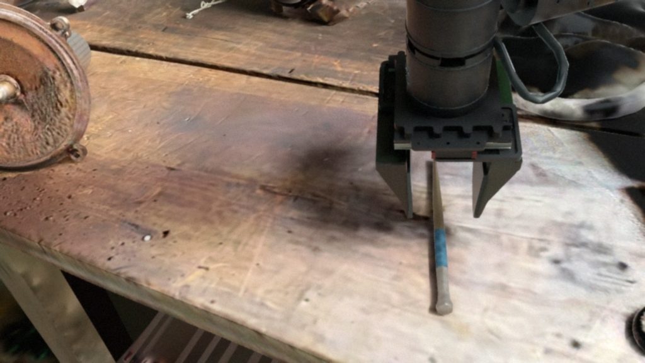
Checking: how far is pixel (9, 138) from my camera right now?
61.2 cm, roughly.
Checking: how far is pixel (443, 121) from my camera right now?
39.2 cm, roughly.
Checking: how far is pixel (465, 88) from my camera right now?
37.0 cm, roughly.
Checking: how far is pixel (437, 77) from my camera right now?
36.4 cm, roughly.
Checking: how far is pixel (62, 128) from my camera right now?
61.0 cm, roughly.
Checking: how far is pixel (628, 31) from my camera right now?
67.5 cm, roughly.
